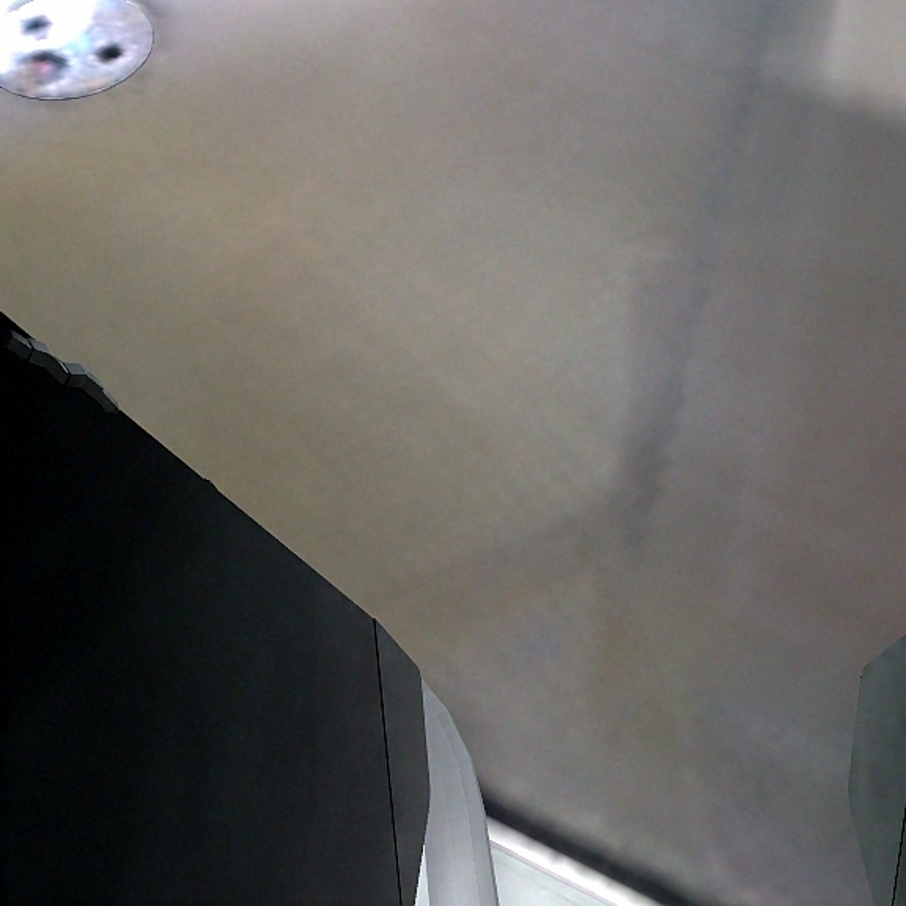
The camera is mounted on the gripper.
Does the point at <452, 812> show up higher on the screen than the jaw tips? no
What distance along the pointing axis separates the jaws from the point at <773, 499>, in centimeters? about 5.4 centimetres
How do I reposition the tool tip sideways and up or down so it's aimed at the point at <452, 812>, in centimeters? 1.6 centimetres to the left, 3.0 centimetres down
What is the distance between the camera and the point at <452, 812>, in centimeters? about 11.5 centimetres
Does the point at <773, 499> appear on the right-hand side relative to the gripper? yes
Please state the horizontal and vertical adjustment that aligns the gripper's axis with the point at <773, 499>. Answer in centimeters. 1.7 centimetres to the right, 1.5 centimetres down
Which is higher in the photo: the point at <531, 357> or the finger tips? the point at <531, 357>
